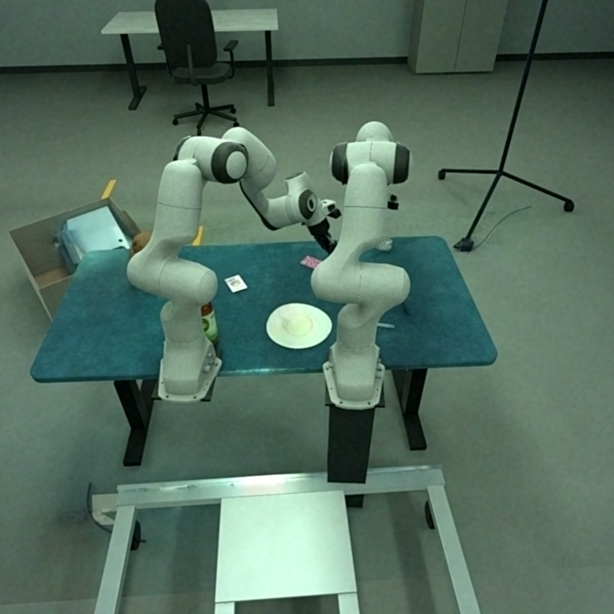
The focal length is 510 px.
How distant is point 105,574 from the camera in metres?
1.643

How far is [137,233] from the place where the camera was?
181.7 centimetres

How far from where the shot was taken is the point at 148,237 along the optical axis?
1.800 metres

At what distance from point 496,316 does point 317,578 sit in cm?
175.0

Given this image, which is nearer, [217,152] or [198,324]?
[217,152]

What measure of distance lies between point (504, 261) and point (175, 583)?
8.273 ft

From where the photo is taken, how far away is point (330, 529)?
1739mm

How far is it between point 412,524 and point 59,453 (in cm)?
148.3

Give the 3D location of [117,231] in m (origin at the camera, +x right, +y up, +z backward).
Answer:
(-1.089, 0.437, -2.945)

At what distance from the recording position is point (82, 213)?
3.087 metres

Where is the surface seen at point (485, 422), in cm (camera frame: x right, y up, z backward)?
(79.8, -51.4, -227.9)

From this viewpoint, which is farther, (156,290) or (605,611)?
(605,611)

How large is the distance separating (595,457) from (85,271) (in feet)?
7.211

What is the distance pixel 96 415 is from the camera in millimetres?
2324

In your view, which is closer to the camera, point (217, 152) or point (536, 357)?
point (217, 152)

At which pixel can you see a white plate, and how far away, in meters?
(289,331), 1.685 meters

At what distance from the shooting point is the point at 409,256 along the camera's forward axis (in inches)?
78.81

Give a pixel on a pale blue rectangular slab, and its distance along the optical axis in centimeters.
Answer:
[100, 223], 300.4 centimeters

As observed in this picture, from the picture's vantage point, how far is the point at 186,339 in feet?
4.712
